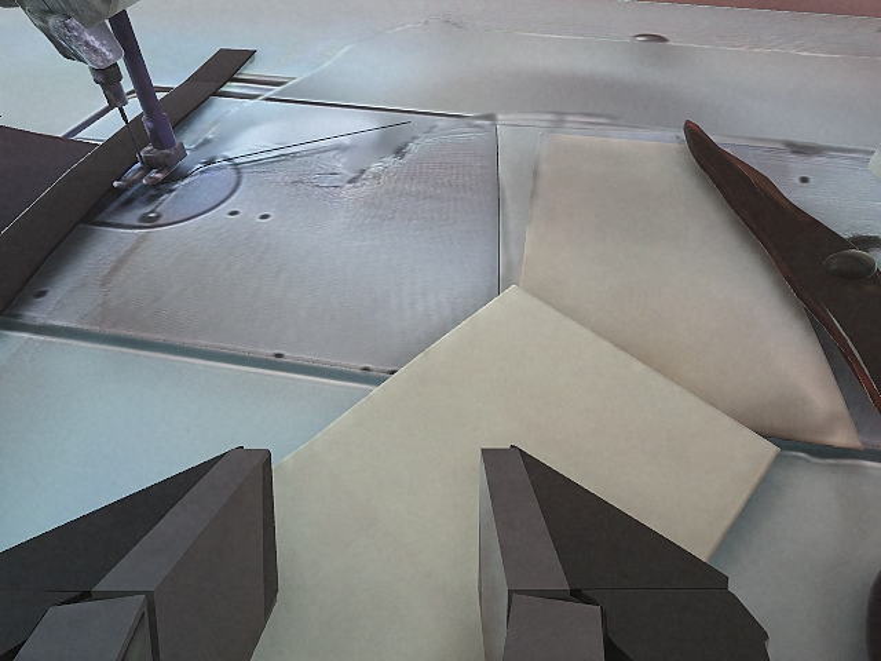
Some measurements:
shift to point the gripper at the flat strip located at 47,216: left by 5.4 in, then up by 2.1 in
gripper translation to the spot at pixel 225,331: left by 2.3 in, then up by 0.7 in, then forward by 3.5 in
the spot at pixel 474,203 from fingertips, gripper axes: right by 1.0 in, then up by 2.4 in, then forward by 5.9 in
the spot at pixel 723,146 from gripper fingertips: 10.2 in
